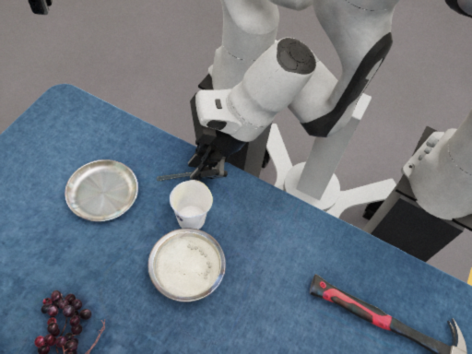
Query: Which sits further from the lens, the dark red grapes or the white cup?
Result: The white cup
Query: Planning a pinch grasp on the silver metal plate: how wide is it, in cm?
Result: Roughly 13.9 centimeters
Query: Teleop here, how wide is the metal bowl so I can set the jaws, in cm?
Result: Roughly 13.6 centimeters
